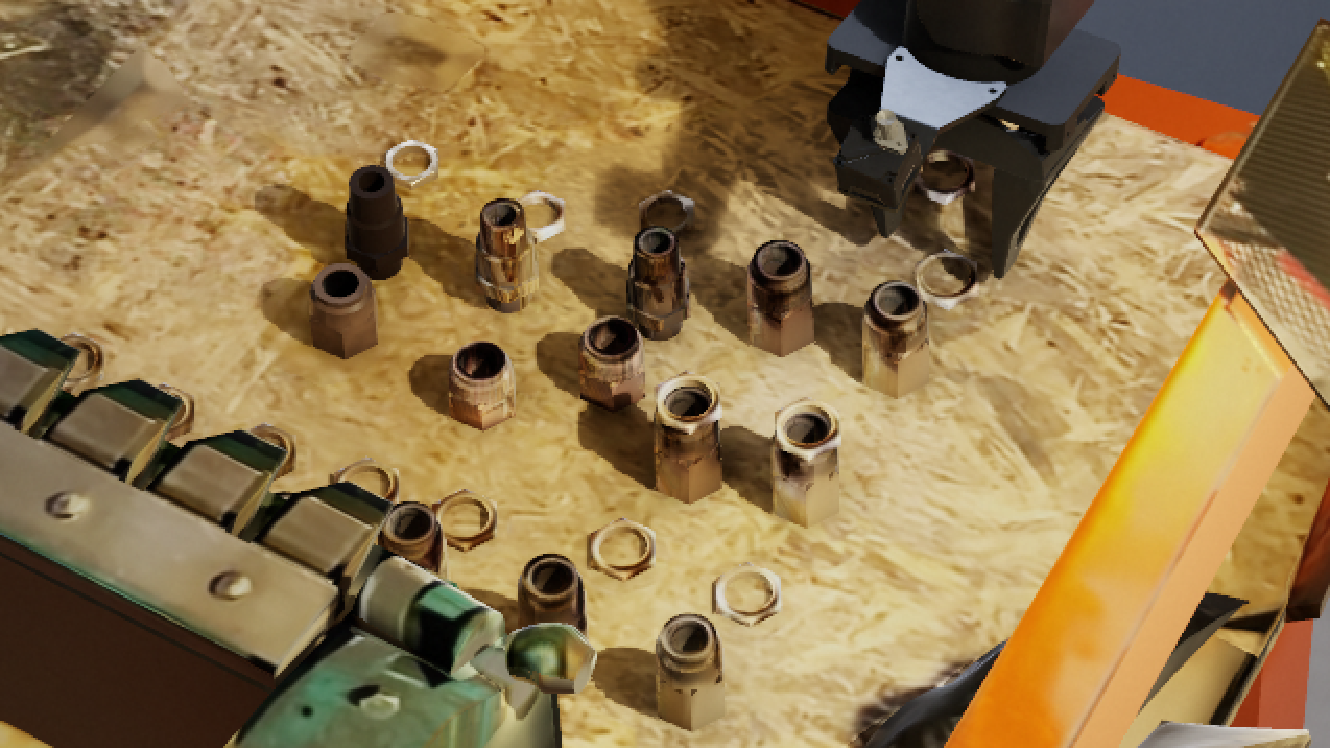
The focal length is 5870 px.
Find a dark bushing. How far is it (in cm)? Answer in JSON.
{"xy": [658, 268], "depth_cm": 231.8}
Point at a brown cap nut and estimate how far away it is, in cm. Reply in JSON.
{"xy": [333, 299], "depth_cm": 232.9}
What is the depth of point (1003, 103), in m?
2.271
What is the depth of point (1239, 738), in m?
1.954
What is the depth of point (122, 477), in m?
2.048
